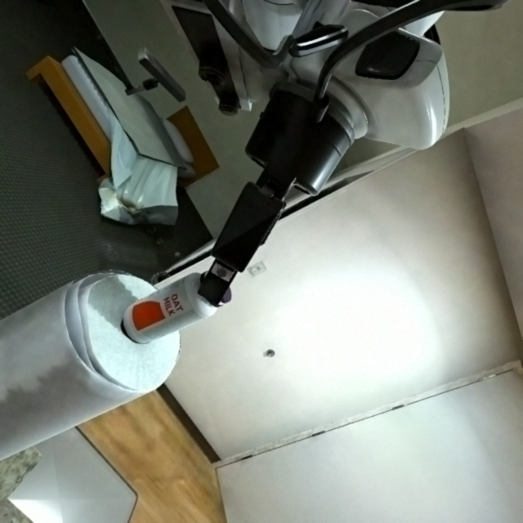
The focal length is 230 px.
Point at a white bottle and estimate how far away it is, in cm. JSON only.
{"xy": [183, 313], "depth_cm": 21.8}
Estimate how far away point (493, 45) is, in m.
1.181
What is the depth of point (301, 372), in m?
1.643
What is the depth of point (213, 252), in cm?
16.1
